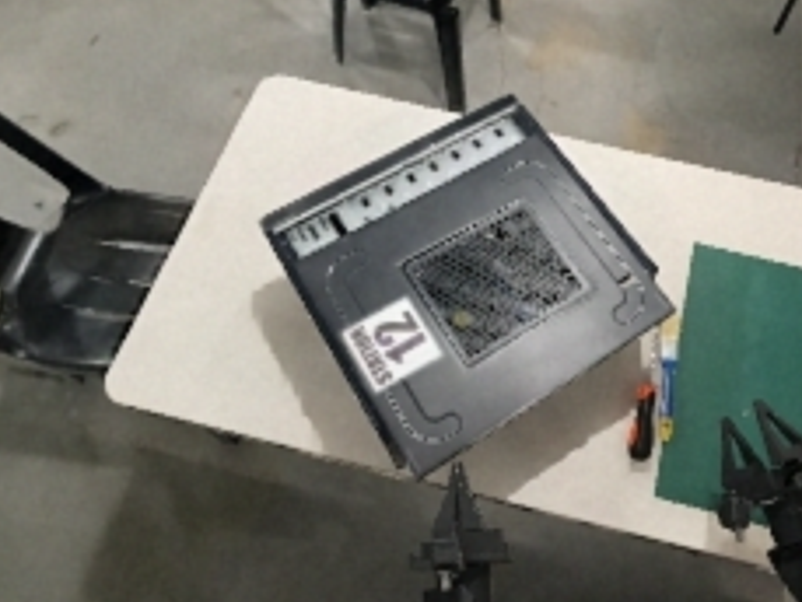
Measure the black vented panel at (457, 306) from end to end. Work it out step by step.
Real size ≈ 38.5 cm
Edge pixels: (354, 372), (602, 215)
Size in the image = √((602 - 354)² + (372 - 215)²) = 294 px
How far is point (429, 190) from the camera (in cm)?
99.9
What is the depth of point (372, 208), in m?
0.989
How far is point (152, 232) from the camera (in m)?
1.493
